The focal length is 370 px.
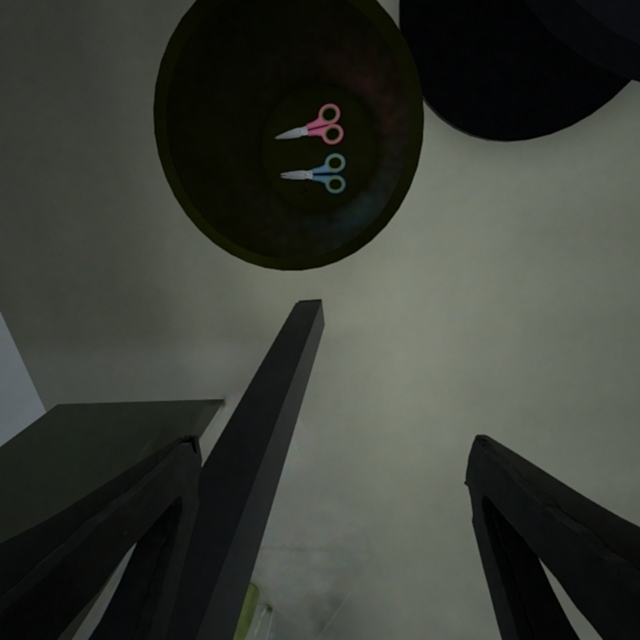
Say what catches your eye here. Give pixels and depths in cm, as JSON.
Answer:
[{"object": "dark green bin", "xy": [327, 53], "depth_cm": 49.7}, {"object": "scissors", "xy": [327, 166], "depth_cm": 66.8}]

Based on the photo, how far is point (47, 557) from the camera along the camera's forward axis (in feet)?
0.161

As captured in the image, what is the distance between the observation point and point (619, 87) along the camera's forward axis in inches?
22.51

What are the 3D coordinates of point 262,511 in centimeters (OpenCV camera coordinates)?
(-5.2, 17.3, 33.0)

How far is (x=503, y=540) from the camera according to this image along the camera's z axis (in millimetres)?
77

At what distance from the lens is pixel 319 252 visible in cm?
45.7

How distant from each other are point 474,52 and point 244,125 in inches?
14.86

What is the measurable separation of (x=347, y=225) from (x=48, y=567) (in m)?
0.505

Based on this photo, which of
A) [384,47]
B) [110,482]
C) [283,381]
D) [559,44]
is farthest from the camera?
[559,44]

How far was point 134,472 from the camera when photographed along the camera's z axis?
0.074 meters

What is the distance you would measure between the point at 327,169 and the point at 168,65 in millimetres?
331

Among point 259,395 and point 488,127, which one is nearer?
point 259,395

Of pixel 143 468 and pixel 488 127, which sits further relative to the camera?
pixel 488 127

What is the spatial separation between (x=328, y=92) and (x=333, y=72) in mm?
73

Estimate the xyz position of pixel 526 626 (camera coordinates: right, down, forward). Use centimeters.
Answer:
(3.8, 5.7, 6.8)

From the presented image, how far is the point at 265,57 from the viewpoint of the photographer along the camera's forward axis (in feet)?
1.619

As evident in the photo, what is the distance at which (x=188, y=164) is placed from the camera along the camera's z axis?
45.6 cm

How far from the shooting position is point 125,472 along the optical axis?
7.4cm
